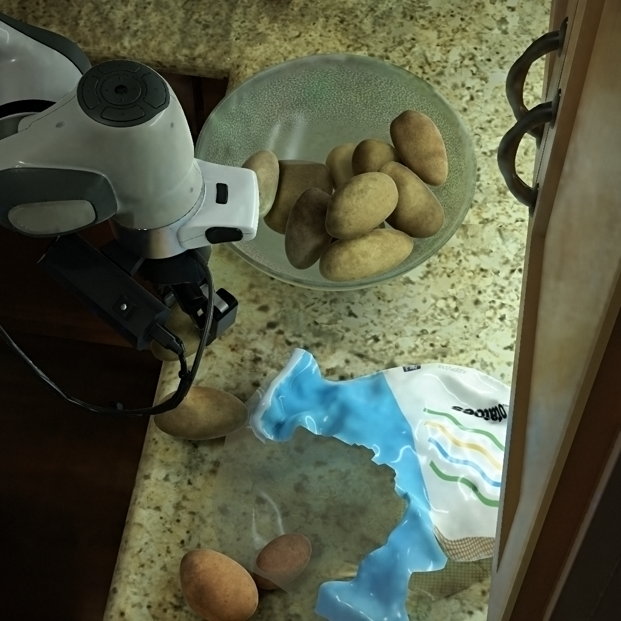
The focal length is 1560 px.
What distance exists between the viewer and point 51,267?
1353 mm

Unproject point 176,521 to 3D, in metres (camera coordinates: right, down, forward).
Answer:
(-0.130, 0.204, 1.506)

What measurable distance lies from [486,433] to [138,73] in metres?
0.478

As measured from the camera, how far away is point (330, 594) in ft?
4.527

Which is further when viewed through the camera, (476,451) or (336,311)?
(336,311)

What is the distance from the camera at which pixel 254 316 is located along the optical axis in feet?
5.321

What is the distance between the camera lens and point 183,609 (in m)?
1.462

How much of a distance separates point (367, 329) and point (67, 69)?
18.47 inches

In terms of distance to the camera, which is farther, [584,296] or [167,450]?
[167,450]

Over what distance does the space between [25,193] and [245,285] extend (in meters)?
0.444

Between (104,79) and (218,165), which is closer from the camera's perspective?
(104,79)

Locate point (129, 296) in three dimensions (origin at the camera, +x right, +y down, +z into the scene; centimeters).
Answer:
(-15.3, -1.2, 131.9)

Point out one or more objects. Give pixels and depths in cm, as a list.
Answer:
- round potato (215, 575): 142.2 cm
- long potato (407, 141): 161.9 cm
- brown potato (362, 249): 156.4 cm

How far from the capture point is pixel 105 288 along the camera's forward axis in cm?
132.9

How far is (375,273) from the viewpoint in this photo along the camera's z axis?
5.166 feet

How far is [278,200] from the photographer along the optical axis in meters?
1.630

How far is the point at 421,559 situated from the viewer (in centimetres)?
137.8

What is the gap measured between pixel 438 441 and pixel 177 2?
0.688 m
